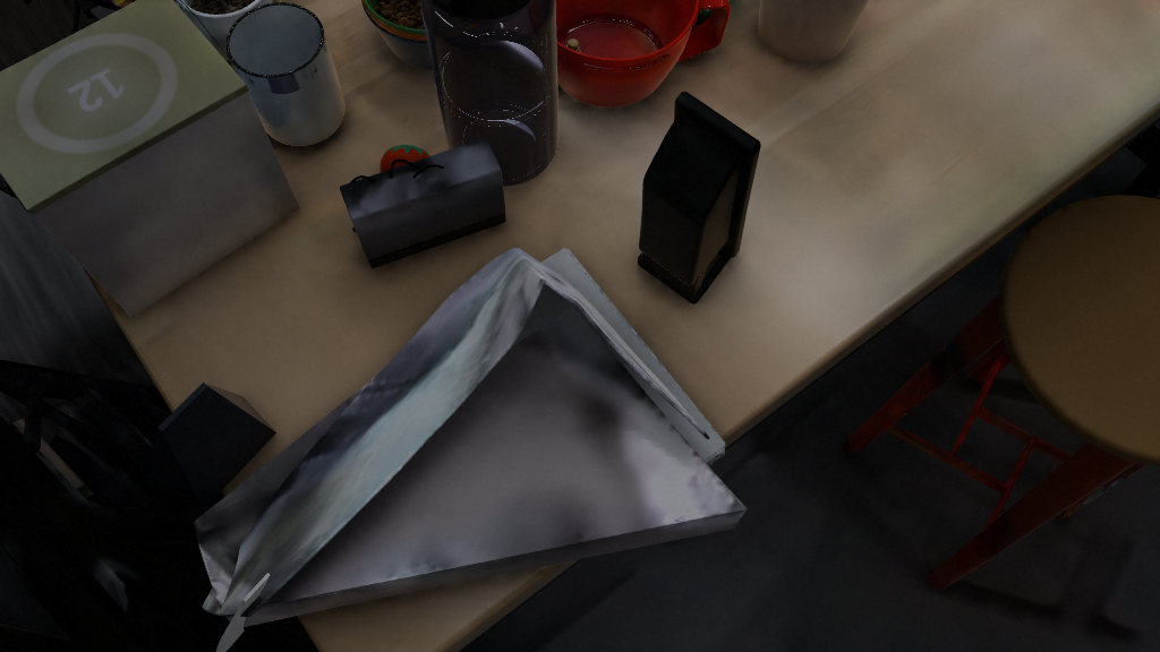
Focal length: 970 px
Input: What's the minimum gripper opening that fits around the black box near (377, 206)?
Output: around 11.3 cm
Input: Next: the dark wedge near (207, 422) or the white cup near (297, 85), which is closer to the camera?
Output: the dark wedge
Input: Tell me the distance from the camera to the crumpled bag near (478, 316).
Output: around 68.1 cm
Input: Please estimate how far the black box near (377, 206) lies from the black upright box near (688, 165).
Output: around 22.6 cm
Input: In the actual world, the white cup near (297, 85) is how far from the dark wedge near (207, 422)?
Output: around 27.1 cm
